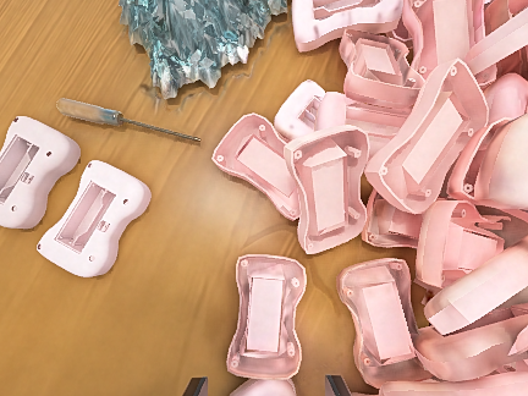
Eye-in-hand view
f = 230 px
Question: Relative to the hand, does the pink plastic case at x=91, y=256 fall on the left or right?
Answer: left

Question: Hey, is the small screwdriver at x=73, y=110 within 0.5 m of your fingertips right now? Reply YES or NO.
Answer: YES

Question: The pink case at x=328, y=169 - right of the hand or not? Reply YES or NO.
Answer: YES

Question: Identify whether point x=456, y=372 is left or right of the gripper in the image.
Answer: right

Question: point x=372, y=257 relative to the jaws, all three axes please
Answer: right 0.085 m, then up 0.054 m, then forward 0.079 m

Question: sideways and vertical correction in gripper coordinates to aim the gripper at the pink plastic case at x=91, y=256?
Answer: left 0.131 m, then up 0.056 m

